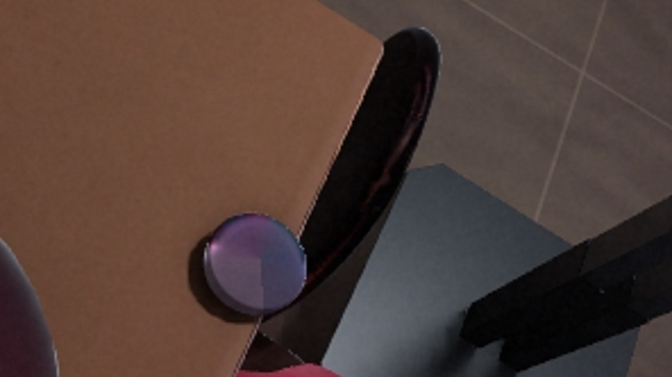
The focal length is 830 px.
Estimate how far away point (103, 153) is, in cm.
44.1
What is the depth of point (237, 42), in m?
0.488
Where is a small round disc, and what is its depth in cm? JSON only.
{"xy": [269, 250], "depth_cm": 43.4}
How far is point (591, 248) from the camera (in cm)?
133.7
